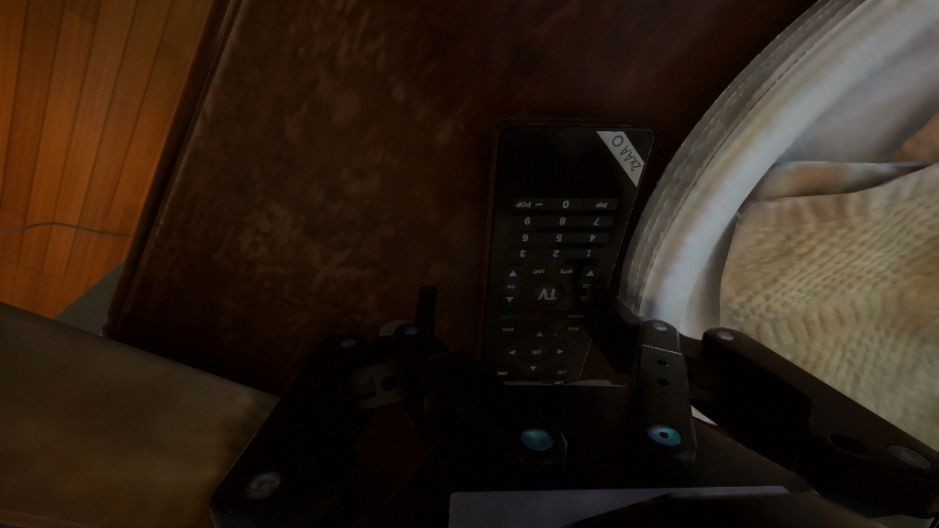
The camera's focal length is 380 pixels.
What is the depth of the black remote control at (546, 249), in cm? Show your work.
Physical span ≈ 5.6 cm
Endpoints: (485, 245), (617, 254)
Span in the image = √((617 - 485)² + (254 - 245)²) = 132 px
Distance = focal length × physical span / span in the image = 380 × 5.6 / 132 = 16.1 cm
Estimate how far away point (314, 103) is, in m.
0.142
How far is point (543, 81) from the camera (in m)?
0.142
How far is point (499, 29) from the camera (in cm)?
13.2
